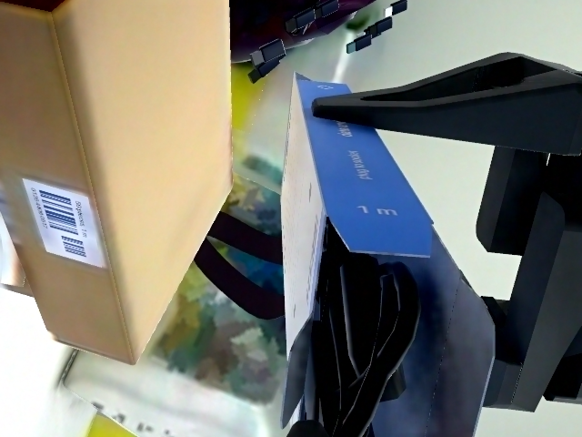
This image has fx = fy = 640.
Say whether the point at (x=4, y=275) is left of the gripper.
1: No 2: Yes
2
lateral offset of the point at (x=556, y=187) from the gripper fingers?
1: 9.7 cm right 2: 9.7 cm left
1
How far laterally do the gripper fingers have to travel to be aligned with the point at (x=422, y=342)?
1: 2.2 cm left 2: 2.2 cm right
2
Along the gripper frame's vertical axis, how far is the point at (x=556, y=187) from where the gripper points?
0.4 cm up
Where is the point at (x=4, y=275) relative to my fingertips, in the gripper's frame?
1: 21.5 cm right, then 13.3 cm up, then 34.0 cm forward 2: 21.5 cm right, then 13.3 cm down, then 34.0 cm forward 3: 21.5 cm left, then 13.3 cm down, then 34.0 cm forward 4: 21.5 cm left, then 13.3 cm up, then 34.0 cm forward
3
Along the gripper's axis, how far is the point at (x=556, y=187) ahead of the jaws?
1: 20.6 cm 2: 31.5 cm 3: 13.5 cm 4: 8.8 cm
3
